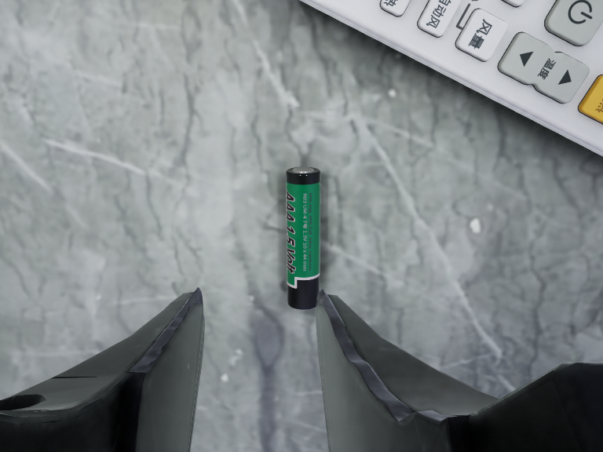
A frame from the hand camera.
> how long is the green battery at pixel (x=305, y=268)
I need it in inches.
around 1.7 in
